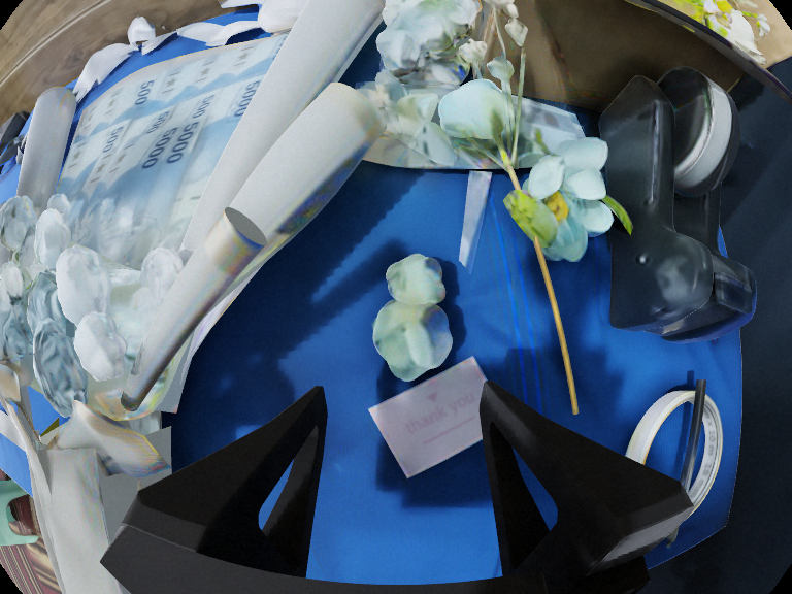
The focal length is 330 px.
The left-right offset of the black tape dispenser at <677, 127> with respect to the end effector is six inches right.
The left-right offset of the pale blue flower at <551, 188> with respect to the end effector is three inches right.
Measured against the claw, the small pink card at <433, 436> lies right.
